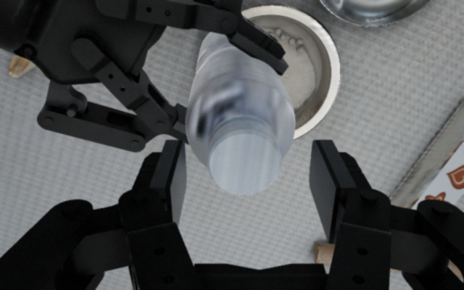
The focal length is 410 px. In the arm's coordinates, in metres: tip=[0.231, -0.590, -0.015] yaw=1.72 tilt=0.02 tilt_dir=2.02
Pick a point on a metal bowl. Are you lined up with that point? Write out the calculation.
Metal bowl: pixel (322, 42)
Spot straight below the gripper: (247, 156)
Offset right in the image ~ 0.081 m
Offset up in the image ~ -0.003 m
Image right, in the arm's axes = (cos(yaw), sin(yaw)) = (cos(1.72), sin(1.72)) = (-0.149, 0.989)
Image up, in the arm's axes = (-sin(yaw), cos(yaw)) = (-0.989, -0.149)
Move = offset right * image right + offset up * image up = 0.081 * (-0.149, 0.989) + (-0.003) * (-0.989, -0.149) = (-0.009, 0.081) m
Goal = tip + move = (0.231, -0.590) + (-0.009, 0.081) = (0.222, -0.509) m
Distance to move = sqrt((-0.009)**2 + 0.081**2) = 0.081 m
Lined up (within 0.02 m)? 0.081 >= 0.02, so no
